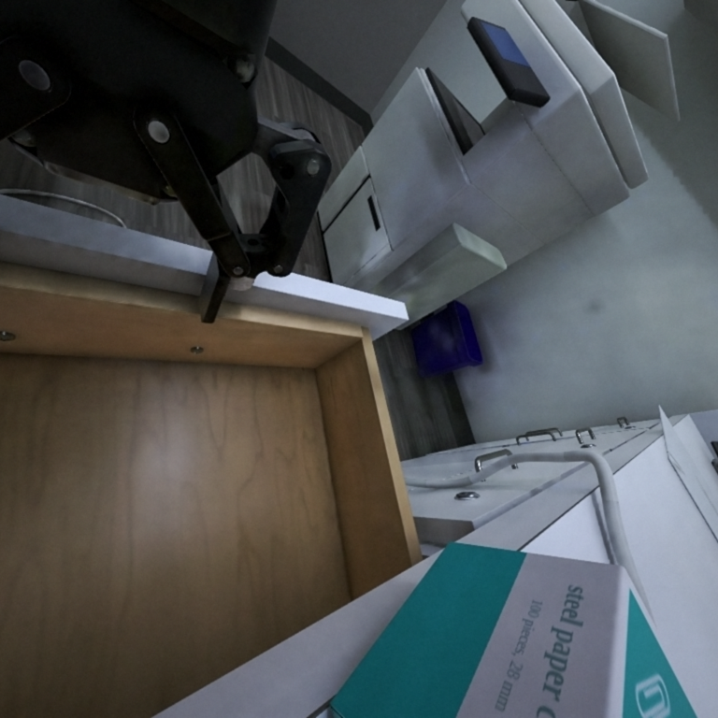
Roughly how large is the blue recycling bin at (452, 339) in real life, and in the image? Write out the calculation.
True size ≈ 34.3 cm
Edge pixels: (437, 312), (451, 371)
Size in the image = √((451 - 437)² + (371 - 312)²) = 61 px
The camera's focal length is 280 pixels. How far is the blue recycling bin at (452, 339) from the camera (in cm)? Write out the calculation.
Depth = focal length · true size / size in the image = 280 · 34.3 / 61 = 157.4 cm
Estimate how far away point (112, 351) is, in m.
0.20
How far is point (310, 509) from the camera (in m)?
0.25
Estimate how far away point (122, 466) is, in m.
0.19
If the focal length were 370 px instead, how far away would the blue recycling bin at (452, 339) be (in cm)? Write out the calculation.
Depth = focal length · true size / size in the image = 370 · 34.3 / 61 = 208.0 cm
